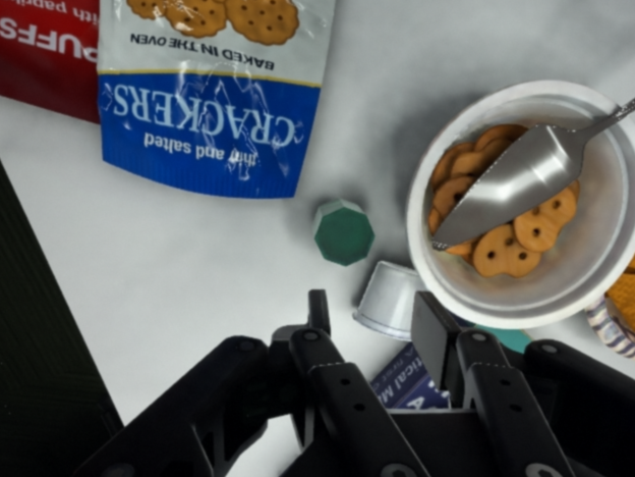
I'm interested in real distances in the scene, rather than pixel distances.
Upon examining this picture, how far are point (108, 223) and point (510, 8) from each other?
12.40 inches

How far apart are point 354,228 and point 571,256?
15.7cm

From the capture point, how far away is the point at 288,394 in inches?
4.66

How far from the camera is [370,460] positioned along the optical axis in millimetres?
72

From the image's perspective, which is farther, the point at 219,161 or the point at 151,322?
the point at 151,322

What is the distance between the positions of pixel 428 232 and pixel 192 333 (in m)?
0.196

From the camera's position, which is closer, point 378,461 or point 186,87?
point 378,461

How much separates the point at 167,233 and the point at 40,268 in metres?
0.956

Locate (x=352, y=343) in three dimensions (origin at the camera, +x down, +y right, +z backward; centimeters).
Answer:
(8.5, 2.8, -34.1)

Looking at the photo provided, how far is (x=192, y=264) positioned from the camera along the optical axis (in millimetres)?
315

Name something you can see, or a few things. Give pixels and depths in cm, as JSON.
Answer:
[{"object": "golden-brown snack", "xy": [558, 217], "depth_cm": 29.0}, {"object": "silver spatula", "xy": [533, 184], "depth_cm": 27.3}, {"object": "green octagonal block", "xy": [345, 227], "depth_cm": 27.3}]

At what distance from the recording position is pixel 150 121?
0.827 feet

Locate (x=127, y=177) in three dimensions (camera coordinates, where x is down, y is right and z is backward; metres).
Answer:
(-0.042, -0.133, -0.296)

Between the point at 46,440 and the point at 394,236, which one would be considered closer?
the point at 394,236

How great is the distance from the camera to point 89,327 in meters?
0.323

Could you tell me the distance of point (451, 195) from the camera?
0.932ft

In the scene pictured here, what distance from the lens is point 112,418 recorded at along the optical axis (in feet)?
3.605

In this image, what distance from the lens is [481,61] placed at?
0.290 meters
